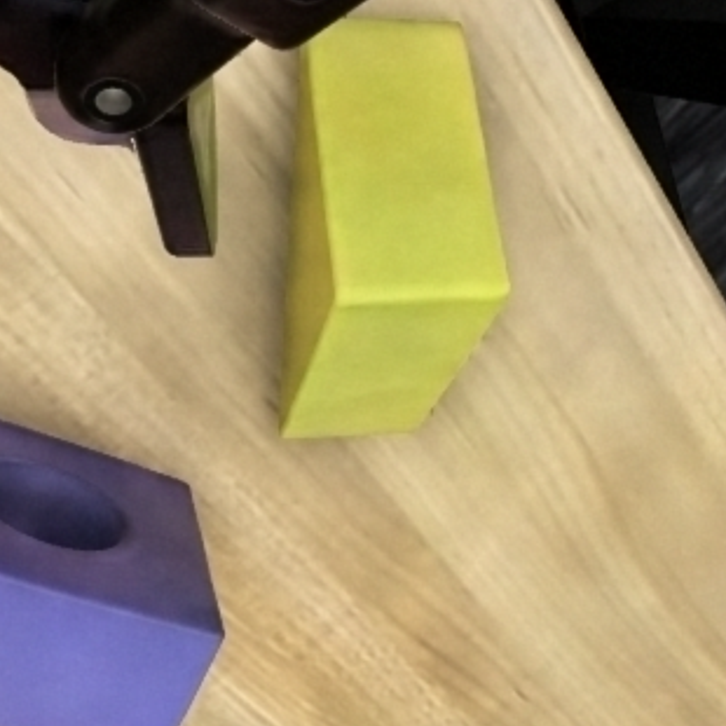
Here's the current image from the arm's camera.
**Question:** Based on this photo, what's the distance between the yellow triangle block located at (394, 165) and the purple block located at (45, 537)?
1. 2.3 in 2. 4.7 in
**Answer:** 2

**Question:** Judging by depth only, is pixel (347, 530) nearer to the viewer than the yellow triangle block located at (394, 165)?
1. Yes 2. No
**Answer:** 2

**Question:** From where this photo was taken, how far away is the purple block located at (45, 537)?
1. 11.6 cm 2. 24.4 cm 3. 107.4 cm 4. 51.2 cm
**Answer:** 2

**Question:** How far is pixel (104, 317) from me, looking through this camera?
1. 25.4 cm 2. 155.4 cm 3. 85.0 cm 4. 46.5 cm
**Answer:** 1

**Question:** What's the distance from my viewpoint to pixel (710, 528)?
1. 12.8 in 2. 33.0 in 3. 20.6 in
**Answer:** 1

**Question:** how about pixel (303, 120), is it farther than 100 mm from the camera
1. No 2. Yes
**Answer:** 2

